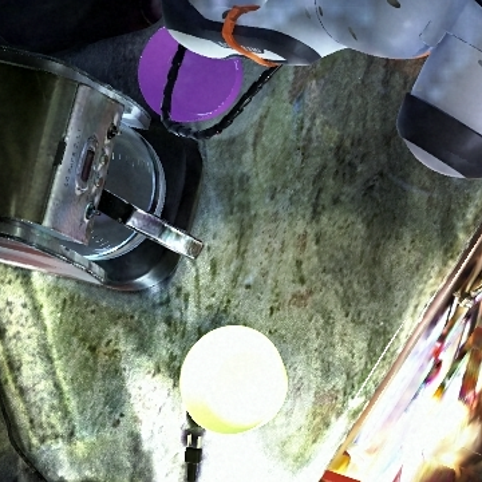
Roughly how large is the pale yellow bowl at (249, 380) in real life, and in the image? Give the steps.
Actual size ≈ 11.6 cm
Edges: (184, 404), (279, 356)
Size in pixels = √((279 − 184)² + (404 − 356)²) = 106 px
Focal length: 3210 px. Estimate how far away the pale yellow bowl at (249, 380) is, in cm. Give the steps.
Distance from the camera = focal length × actual size / size in pixels = 3210 × 11.6 / 106 = 351.3 cm
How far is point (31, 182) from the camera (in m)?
3.264
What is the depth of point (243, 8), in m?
3.091
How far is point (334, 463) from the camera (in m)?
3.557
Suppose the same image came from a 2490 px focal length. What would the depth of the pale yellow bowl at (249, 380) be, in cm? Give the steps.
Distance from the camera = focal length × actual size / size in pixels = 2490 × 11.6 / 106 = 272.5 cm
